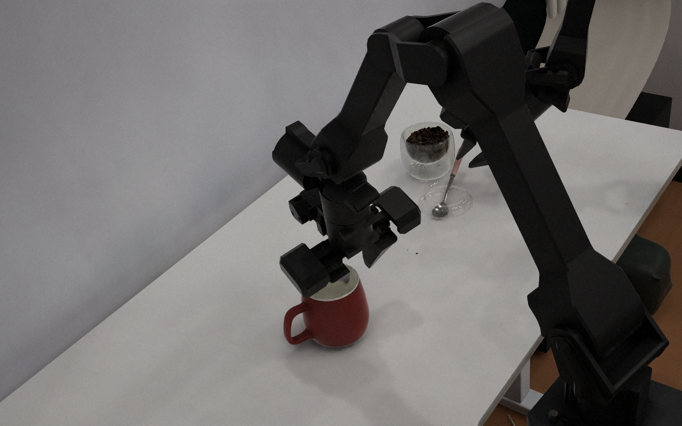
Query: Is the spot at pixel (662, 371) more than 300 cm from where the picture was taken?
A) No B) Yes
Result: A
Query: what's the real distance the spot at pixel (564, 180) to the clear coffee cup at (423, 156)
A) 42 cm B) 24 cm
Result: B
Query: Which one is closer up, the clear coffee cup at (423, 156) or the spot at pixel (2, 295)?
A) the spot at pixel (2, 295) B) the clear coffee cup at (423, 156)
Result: A
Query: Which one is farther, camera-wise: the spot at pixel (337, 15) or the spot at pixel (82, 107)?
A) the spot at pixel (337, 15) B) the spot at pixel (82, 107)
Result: A
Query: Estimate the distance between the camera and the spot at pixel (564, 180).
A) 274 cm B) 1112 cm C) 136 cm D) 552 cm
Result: C
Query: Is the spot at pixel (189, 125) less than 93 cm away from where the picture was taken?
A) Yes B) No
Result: B
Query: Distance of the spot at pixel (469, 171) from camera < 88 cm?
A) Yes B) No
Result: B
